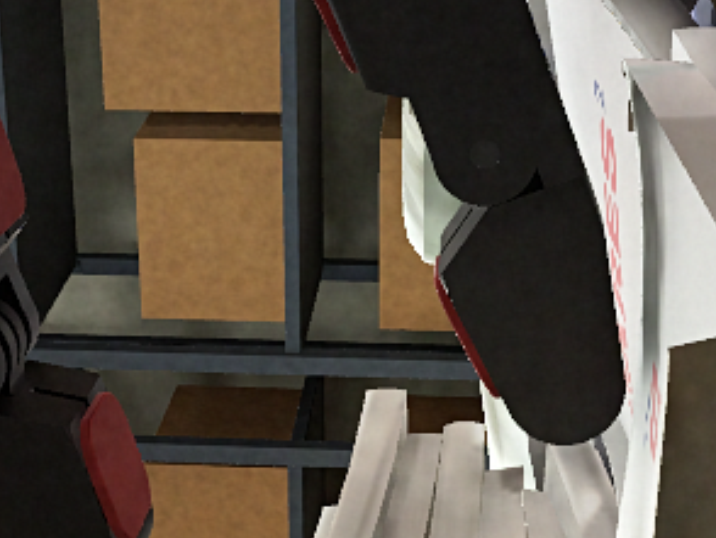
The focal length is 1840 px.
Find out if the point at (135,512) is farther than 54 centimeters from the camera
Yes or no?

no

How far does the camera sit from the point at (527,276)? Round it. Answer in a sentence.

The point at (527,276) is at a depth of 38 centimeters.

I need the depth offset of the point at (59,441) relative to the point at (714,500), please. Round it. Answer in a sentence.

Seen from the camera, the point at (59,441) lies further off than the point at (714,500) by about 18 centimeters.

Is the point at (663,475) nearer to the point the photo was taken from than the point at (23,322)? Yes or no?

yes

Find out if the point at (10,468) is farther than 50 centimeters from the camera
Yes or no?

no

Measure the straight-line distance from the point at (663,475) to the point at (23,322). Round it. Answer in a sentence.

In the real scene, the point at (663,475) and the point at (23,322) are separated by 24 centimeters, point to point.

